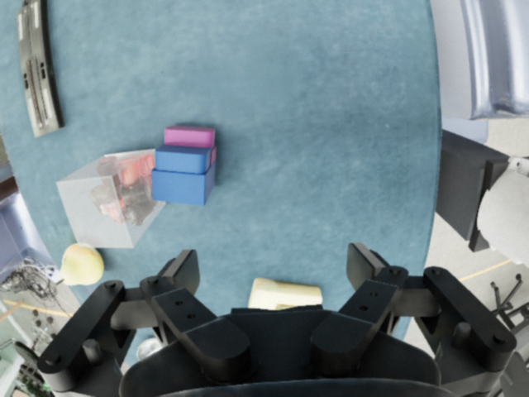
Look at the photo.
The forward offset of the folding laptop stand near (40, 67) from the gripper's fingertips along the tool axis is 14.1 centimeters.
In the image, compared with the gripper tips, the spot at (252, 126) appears higher.
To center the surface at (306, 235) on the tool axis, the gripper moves 5.5 centimeters to the right and 5.8 centimeters down.
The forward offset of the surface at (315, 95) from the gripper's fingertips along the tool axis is 17.5 centimeters.
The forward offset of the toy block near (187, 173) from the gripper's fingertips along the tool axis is 13.4 centimeters.
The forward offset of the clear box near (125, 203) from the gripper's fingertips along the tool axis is 10.2 centimeters.
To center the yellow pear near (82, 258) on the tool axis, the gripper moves 29.4 centimeters to the left and 9.4 centimeters down.
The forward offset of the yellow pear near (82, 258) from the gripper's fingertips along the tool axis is 18.0 centimeters.
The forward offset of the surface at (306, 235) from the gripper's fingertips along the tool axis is 22.1 centimeters.
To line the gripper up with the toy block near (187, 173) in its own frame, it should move 8.8 centimeters to the left and 3.9 centimeters up.
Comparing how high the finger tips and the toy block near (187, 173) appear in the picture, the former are lower.
